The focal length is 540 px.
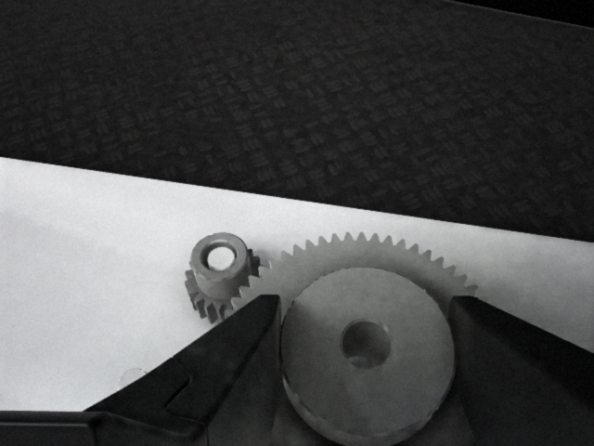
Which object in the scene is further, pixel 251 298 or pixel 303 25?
pixel 303 25

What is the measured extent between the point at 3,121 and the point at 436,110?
176 mm

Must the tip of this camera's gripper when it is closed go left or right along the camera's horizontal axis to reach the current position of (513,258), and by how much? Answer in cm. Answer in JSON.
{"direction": "right", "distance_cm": 5.6}

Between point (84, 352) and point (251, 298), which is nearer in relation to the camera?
point (251, 298)

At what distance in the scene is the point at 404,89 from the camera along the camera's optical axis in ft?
0.739

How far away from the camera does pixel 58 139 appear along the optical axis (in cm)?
21.3

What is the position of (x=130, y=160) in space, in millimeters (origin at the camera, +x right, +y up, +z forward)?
(-63, 24, 206)

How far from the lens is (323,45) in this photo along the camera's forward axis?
0.244m

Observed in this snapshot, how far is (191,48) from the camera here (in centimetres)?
24.5

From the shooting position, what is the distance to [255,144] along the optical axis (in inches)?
8.24

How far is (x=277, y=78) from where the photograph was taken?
23.2cm

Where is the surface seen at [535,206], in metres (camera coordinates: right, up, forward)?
(0.083, 0.006, 0.189)

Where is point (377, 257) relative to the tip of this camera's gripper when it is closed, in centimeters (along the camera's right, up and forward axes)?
(0.6, 1.2, 1.6)

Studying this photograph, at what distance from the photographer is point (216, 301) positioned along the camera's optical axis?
151mm

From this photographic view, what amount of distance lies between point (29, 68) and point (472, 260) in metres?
0.204

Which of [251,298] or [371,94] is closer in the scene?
[251,298]

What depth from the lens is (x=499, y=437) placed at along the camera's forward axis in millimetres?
83

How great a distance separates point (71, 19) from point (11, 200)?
0.117 meters

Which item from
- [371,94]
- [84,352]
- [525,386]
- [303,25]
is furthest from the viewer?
[303,25]

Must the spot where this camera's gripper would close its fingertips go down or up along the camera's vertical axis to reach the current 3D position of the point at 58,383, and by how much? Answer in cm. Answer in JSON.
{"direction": "down", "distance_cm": 2.4}

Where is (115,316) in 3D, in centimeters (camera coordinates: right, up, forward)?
(-5.4, -2.8, 16.0)

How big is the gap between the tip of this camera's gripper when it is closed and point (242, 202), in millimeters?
86

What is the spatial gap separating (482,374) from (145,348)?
0.099 m

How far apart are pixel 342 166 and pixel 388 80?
5.3 cm

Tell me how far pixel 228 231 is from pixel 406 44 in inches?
5.03

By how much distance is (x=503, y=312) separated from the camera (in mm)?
94

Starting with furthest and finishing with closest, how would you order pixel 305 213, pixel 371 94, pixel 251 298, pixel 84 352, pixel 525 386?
pixel 371 94 → pixel 305 213 → pixel 84 352 → pixel 251 298 → pixel 525 386
